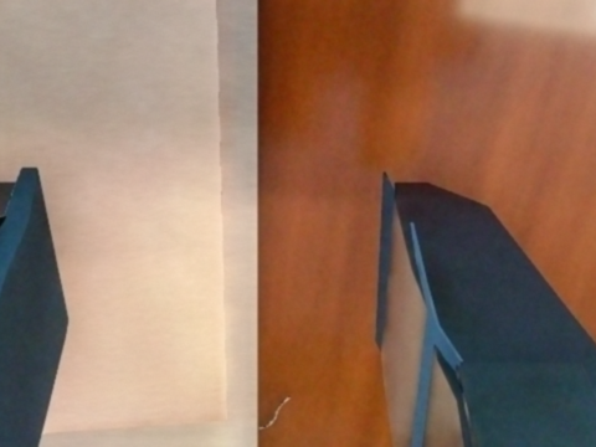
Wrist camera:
Input: How far is point 350,251 to point 399,289? (Unit: centimetres) Leave out the unit.
Output: 4.3
Input: What distance separates point 399,289 from the camera? (Unit: centimetres) Leave out the unit.
Output: 9.8
Input: What distance is point 494,335 from the camera at? (Unit: centimetres) Leave out the unit.
Output: 7.9
Input: How far away from the viewer does point 350,251 sit? (Unit: centimetres) Leave out the unit.
Output: 14.1
Input: closer to camera: point 4,230 or point 92,293?
Output: point 4,230
Input: Distance of point 544,441 from the lens? (Unit: centimetres) Leave out the unit.
Output: 6.7
Input: Distance of point 518,410 from the lens? (Unit: centimetres) Leave out the unit.
Output: 6.9
